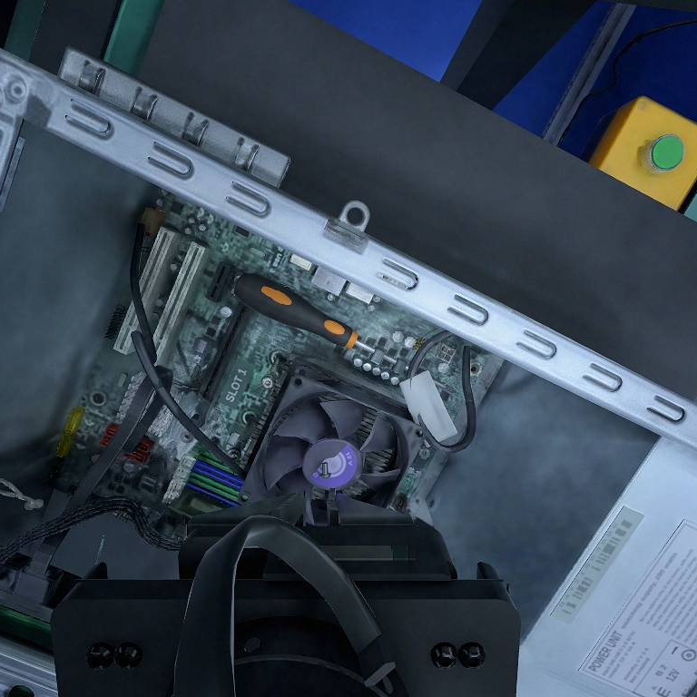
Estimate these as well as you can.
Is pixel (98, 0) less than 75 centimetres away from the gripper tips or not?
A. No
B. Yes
B
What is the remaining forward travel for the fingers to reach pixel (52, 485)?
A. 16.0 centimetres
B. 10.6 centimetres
B
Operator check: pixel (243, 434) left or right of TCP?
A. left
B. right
A
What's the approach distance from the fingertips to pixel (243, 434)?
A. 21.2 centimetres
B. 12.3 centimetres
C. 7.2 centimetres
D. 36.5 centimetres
C
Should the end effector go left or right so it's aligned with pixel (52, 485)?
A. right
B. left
B
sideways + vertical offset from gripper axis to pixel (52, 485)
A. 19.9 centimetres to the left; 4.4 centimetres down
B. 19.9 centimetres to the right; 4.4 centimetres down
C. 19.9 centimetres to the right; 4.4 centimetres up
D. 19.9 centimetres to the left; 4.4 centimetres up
A
